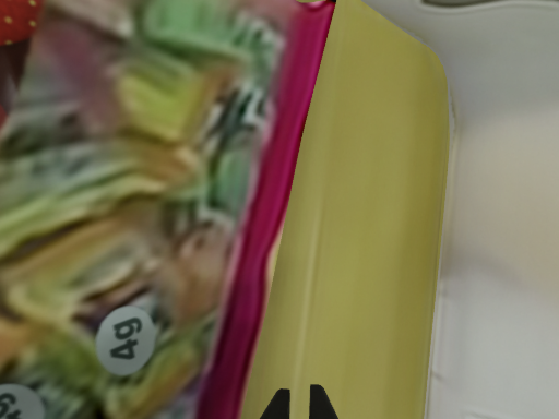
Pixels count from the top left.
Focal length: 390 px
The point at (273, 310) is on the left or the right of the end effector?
The answer is left.

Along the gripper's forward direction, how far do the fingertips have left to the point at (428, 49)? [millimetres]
Looks like 166 millimetres.

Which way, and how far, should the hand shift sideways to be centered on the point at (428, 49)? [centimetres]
Roughly 6.7 centimetres to the right.

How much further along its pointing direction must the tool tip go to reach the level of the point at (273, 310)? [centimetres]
6.0 centimetres from the fingertips.

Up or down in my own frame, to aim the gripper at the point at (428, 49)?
Shift up.

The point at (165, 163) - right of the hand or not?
nope

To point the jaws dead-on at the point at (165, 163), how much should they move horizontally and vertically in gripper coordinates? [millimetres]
Move 38 millimetres to the left and 62 millimetres up.

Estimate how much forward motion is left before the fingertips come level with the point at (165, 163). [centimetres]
Roughly 1.8 centimetres ahead of the tips.

